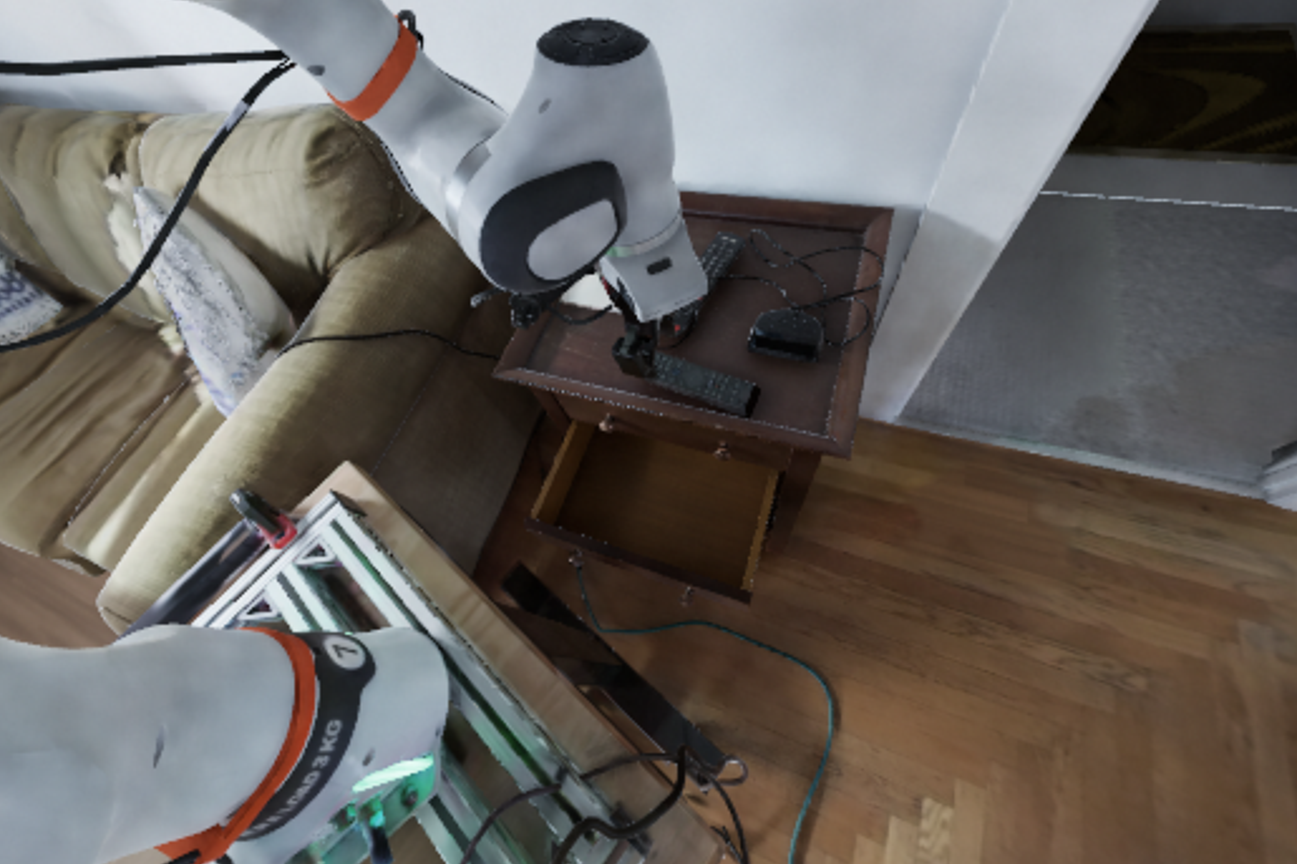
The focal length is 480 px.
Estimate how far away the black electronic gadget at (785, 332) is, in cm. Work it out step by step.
True span ≈ 9.2 cm
Edges: (753, 327), (823, 340)
Span in the image = √((823 - 753)² + (340 - 327)²) = 71 px
Distance = focal length × true span / span in the image = 480 × 9.2 / 71 = 62.2 cm
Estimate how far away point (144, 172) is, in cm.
100.2
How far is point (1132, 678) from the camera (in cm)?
95.8
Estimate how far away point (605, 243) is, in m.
0.344
